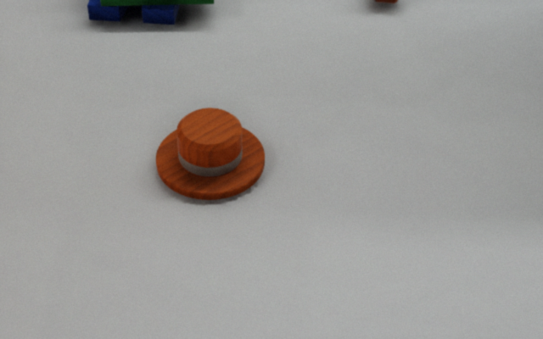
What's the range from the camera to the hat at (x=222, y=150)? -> Maybe 11.6 inches.
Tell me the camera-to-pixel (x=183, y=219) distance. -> 11.6 inches or so.
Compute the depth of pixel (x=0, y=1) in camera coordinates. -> Looks like 15.0 inches.
